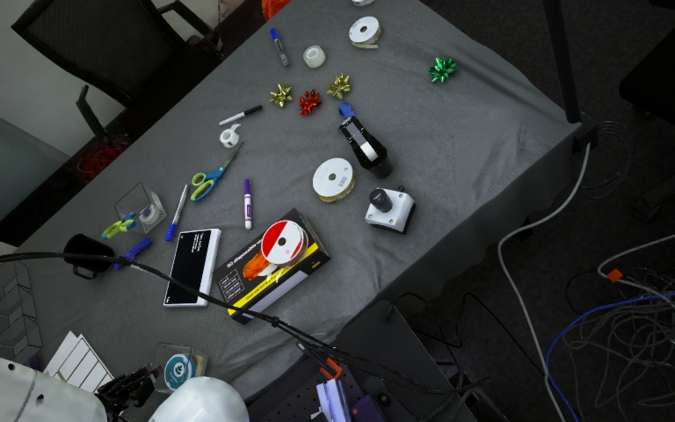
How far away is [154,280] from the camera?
4.275ft

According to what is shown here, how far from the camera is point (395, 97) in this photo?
47.40 inches

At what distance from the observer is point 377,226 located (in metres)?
1.06

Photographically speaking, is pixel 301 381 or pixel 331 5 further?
pixel 331 5

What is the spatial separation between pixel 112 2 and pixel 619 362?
2106 millimetres

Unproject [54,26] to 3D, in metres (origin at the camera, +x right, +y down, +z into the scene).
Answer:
(-1.052, -0.685, 1.888)

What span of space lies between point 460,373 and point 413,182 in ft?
1.31

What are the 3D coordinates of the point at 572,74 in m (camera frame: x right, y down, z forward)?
(0.407, -0.236, 0.878)

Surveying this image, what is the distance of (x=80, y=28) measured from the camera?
1926 mm

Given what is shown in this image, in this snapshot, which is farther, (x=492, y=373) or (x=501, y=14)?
(x=501, y=14)

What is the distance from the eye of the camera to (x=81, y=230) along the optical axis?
4.970ft

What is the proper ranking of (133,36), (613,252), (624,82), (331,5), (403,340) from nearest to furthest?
(403,340) < (624,82) < (331,5) < (613,252) < (133,36)

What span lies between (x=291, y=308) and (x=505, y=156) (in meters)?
0.55

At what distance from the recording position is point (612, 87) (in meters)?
1.74

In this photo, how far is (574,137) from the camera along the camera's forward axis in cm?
100.4

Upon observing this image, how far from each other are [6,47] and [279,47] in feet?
5.32

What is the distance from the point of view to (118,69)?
2.08 metres
